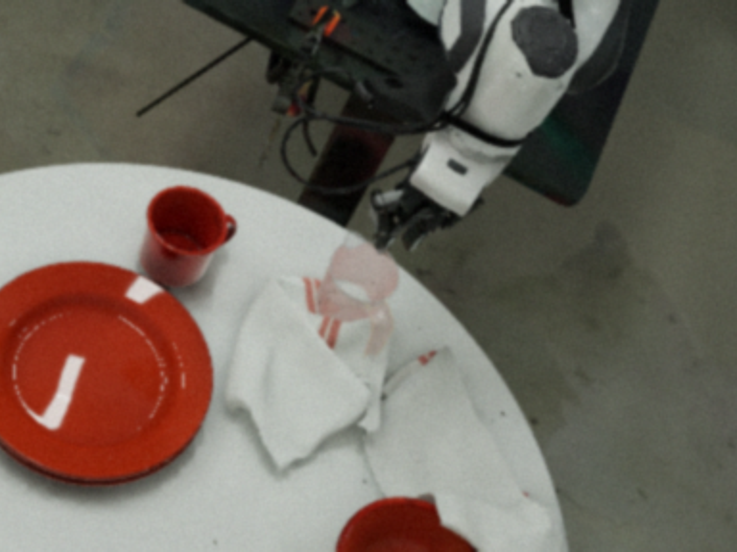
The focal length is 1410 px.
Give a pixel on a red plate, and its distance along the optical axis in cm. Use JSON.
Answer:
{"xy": [77, 345], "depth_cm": 150.5}

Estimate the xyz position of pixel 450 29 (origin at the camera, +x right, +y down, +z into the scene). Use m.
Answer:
(0.079, -0.238, 1.365)

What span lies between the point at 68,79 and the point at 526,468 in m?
1.39

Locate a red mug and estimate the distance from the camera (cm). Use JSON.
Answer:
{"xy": [196, 211], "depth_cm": 160.5}

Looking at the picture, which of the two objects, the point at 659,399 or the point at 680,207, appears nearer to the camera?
the point at 659,399

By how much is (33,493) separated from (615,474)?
4.635 ft

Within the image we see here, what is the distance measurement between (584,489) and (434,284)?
1.544 feet

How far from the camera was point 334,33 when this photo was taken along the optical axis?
1.79m

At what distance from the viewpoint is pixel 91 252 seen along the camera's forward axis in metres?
1.59

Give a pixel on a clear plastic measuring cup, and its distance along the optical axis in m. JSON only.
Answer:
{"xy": [357, 257], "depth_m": 1.628}

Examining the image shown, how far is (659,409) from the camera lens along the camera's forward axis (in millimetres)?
2698

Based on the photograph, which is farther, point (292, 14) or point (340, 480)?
point (292, 14)

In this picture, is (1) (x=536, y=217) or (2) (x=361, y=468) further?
(1) (x=536, y=217)

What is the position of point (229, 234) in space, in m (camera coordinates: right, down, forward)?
(-0.160, -0.047, 1.626)

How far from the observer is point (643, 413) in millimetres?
2680

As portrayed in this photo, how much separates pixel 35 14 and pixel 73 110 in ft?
0.77

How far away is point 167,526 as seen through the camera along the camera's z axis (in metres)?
1.45

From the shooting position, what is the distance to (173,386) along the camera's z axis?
151.3 centimetres

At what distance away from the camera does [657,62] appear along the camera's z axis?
10.599ft

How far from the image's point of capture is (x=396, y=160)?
2811 millimetres
